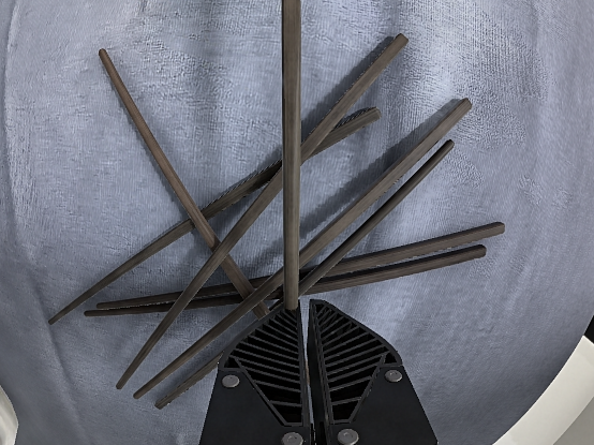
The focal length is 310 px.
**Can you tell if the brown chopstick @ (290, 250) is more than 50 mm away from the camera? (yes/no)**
Yes.

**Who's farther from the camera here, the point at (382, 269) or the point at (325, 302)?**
point at (382, 269)

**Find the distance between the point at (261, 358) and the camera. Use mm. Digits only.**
81

